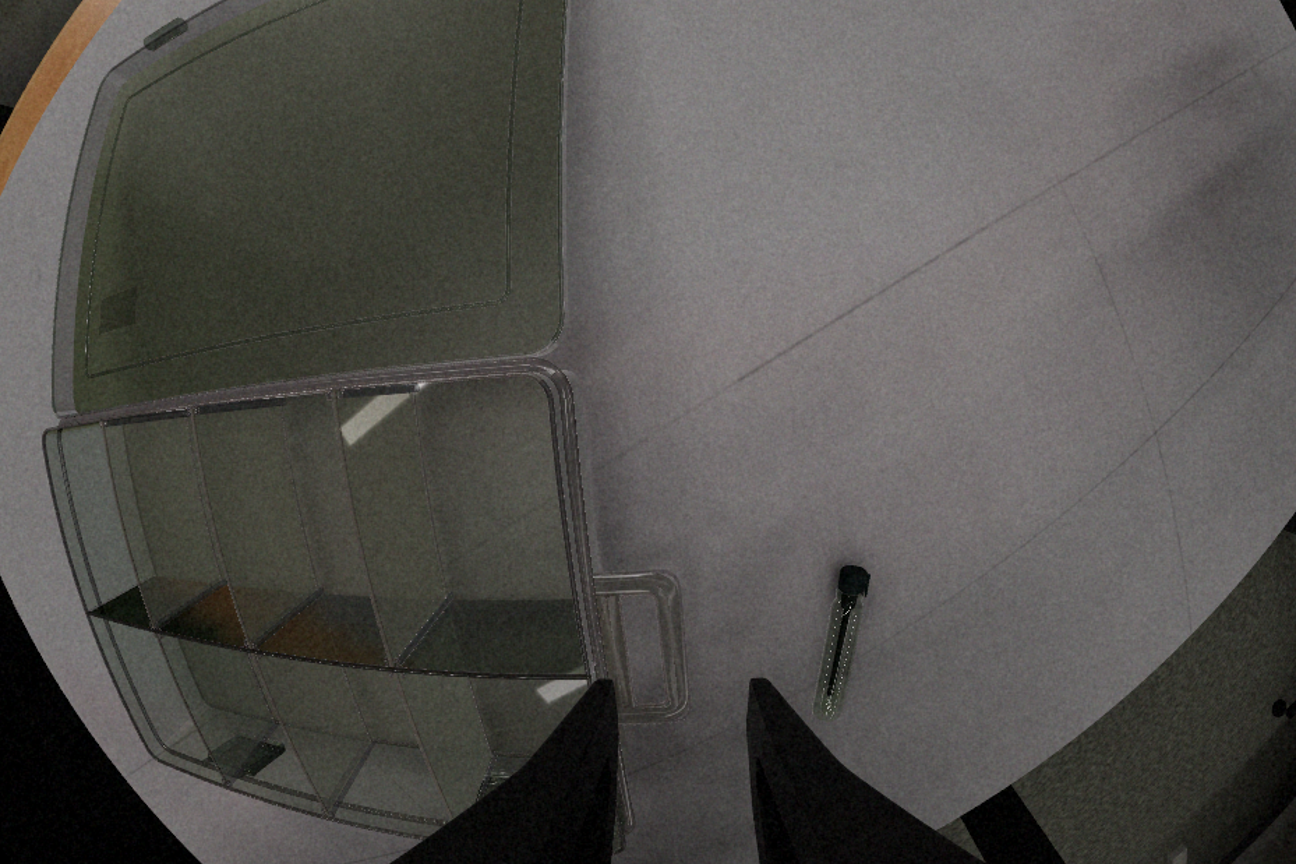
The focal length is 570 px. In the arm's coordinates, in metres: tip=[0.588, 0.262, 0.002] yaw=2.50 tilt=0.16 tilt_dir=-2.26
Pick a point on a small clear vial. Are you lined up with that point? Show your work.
Small clear vial: at (844, 614)
Going straight down, the gripper lands at: (680, 643)
Offset right in the image ≈ 0.045 m
Offset up in the image ≈ -0.009 m (as if seen from straight overhead; perspective puts the point's pixel above the landing spot)
Image right, in the arm's axes = (cos(yaw), sin(yaw)) = (cos(2.50), sin(2.50)) = (-0.801, 0.598)
Image up, in the arm's axes = (-sin(yaw), cos(yaw)) = (-0.598, -0.801)
Move = offset right · image right + offset up · image up = 0.045 · (-0.801, 0.598) + (-0.009) · (-0.598, -0.801) = (-0.031, 0.034) m
New position = tip + move = (0.588, 0.262) + (-0.031, 0.034) = (0.557, 0.296) m
Distance to move = √((-0.031)² + 0.034²) = 0.046 m
Lined up (within 0.02 m)? 0.046 ≥ 0.02, so no
